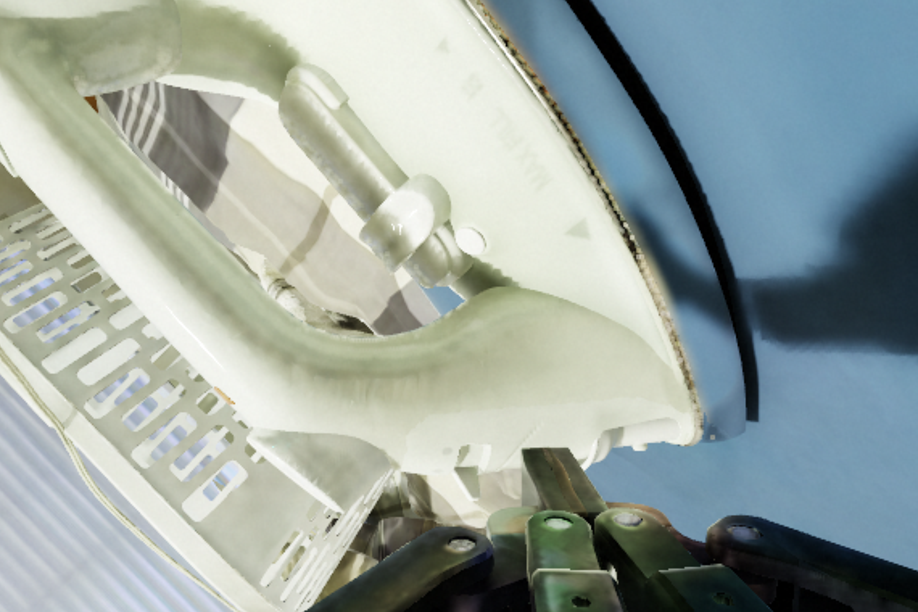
In the direction the gripper is pointing, how far off is the white iron at (564,234)? 2.6cm.
Tell the distance of the fingers tips to point (872,387). 9.6cm.
Tell me how to nudge the arm so it's aiming right at the white iron at (564,234). Right 0.8cm, then up 6.0cm.
closest to fingertips? point (388,366) / point (667,52) Point (388,366).
